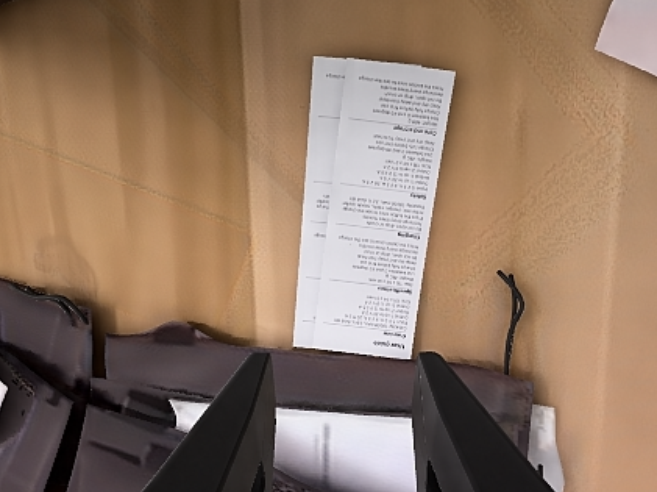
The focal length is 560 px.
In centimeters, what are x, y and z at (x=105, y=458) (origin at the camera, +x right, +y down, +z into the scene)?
(-10.5, 10.0, 26.4)

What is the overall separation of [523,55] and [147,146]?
0.175m

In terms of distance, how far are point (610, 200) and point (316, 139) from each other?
0.460 feet

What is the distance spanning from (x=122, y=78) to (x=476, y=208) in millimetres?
172

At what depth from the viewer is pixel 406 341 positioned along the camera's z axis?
0.880ft

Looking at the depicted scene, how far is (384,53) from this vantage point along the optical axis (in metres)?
0.249

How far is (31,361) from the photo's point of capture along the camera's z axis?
273mm

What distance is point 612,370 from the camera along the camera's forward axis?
0.899 ft

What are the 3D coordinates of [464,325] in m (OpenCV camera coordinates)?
(0.066, 0.039, 0.271)

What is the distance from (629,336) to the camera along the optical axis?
0.270 meters

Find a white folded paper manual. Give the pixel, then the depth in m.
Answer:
(389,185), 0.257 m

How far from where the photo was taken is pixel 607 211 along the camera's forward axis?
259mm

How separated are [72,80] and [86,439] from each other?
0.544 ft

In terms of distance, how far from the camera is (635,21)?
0.240 m

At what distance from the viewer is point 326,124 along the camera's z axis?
25.3 cm

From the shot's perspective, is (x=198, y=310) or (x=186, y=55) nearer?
(x=186, y=55)

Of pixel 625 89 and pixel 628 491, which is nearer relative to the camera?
pixel 625 89
